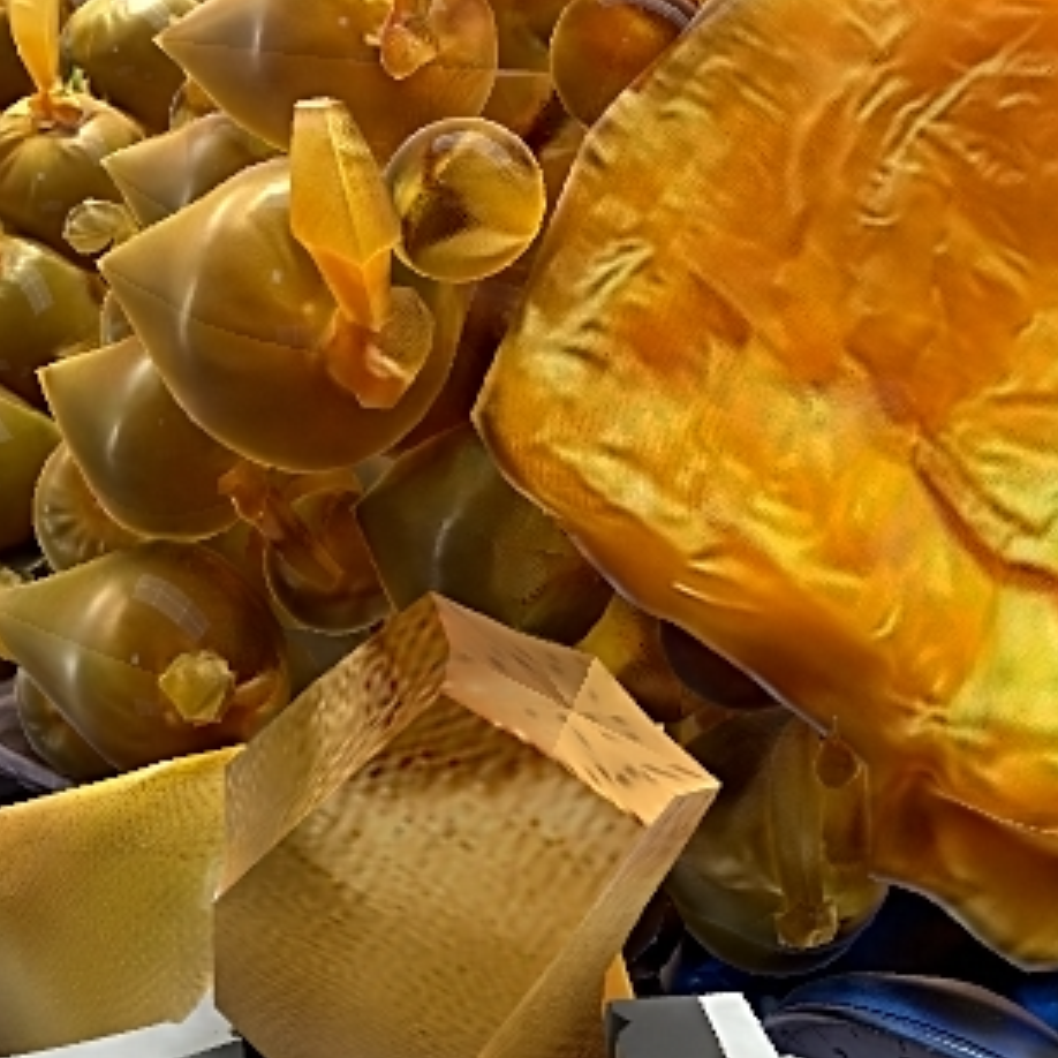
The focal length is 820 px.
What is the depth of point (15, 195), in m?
0.474
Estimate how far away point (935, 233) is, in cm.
26.5
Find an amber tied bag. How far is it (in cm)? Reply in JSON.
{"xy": [295, 326], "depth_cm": 26.8}
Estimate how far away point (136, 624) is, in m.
0.337
